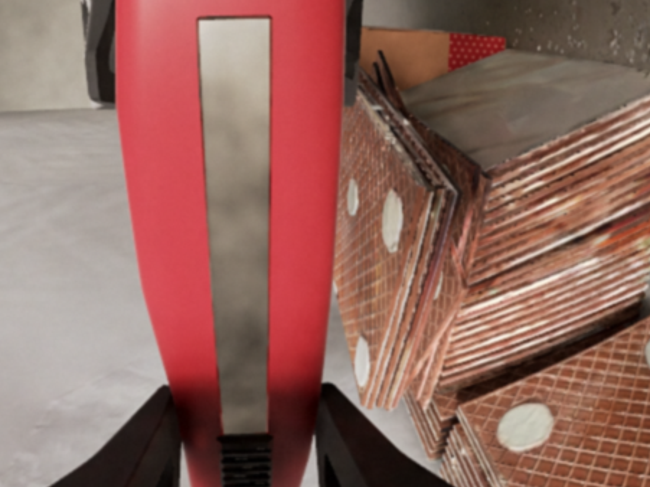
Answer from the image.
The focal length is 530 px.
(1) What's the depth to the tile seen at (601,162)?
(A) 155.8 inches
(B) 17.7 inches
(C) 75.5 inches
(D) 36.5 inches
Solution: (B)
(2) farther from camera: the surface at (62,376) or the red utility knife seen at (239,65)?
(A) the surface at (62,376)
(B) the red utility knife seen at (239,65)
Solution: (A)
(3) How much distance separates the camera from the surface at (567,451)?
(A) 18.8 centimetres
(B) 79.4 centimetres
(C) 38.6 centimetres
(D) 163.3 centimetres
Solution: (C)
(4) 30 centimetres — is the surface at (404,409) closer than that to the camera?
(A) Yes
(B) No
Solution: (B)
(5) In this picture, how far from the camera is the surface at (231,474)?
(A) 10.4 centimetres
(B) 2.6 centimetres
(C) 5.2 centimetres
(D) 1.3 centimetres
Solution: (A)
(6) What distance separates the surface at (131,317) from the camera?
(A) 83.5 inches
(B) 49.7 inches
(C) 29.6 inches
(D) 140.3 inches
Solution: (C)
